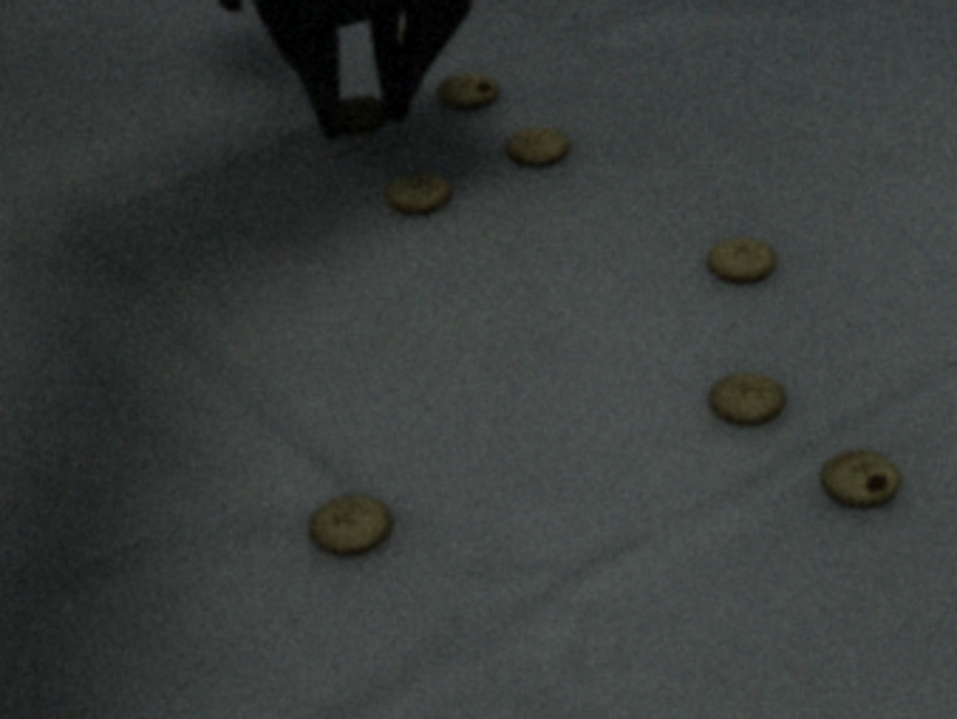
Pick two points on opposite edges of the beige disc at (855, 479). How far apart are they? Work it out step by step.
Real size ≈ 2.5 cm
Opposite edges: (821, 479), (903, 479)
Size in the image = 903 - 821 = 82 px
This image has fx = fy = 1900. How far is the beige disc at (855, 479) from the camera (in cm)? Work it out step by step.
Depth = focal length * real size / size in the image = 1900 * 2.5 / 82 = 57.9 cm
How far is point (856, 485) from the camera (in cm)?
57.9
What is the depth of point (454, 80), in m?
0.75
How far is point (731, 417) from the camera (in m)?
0.60
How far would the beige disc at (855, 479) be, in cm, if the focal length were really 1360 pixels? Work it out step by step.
Depth = focal length * real size / size in the image = 1360 * 2.5 / 82 = 41.5 cm
